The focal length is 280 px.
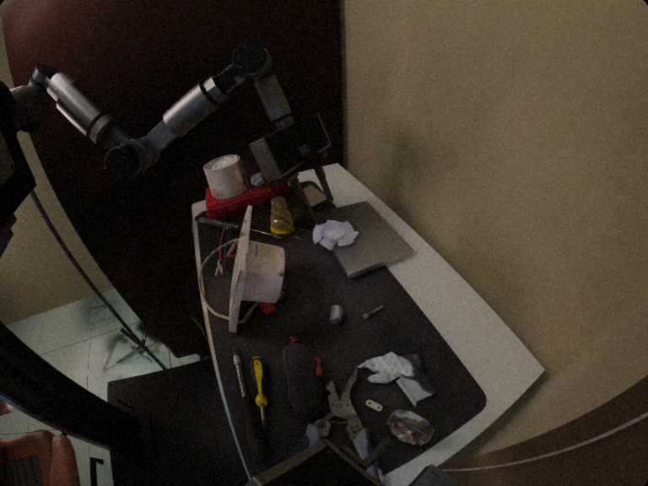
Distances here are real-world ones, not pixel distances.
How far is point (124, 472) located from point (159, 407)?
0.291 metres

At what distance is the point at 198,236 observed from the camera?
63.2 cm

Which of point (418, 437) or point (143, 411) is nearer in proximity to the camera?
point (418, 437)

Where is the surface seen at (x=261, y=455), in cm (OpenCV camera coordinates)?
(-7.9, 26.8, 27.2)

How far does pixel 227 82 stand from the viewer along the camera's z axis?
40.4 centimetres

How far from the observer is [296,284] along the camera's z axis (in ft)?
1.675

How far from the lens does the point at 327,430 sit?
12.03 inches

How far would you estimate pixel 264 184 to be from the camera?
71.3 cm

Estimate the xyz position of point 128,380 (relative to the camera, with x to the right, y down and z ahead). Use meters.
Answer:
(-0.729, 0.515, 0.764)

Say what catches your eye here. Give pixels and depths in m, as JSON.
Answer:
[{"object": "flat silver-grey slab", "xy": [374, 237], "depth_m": 0.576}, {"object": "white impeller", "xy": [329, 240], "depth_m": 0.564}, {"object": "white fan housing", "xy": [256, 266], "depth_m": 0.406}, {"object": "grey handled wire stripper", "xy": [341, 406], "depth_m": 0.329}, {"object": "white cylinder", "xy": [233, 177], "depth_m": 0.645}, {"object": "black handled screwdriver", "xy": [258, 448], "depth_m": 0.277}]

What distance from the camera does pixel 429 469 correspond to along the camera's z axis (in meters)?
0.121

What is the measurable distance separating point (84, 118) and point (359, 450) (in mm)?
682

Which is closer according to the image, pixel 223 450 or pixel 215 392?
pixel 223 450

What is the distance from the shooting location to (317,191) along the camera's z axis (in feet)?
2.435

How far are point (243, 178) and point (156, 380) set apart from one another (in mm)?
773

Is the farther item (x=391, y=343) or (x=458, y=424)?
(x=391, y=343)

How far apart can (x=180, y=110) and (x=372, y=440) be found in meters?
0.592

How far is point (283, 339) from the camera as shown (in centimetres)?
42.5
